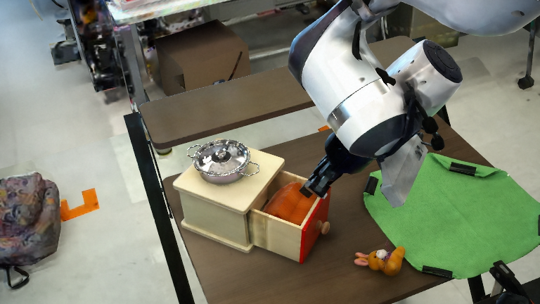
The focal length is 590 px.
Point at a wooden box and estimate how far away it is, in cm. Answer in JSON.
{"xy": [245, 205], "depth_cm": 98.9}
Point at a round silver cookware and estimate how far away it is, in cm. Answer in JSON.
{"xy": [213, 165], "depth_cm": 102.7}
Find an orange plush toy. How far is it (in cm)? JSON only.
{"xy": [386, 263], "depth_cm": 98.6}
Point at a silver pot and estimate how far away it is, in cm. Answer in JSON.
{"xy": [217, 180], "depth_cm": 101.8}
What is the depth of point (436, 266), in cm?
100.4
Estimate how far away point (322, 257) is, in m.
1.037
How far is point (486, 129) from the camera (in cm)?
240.6
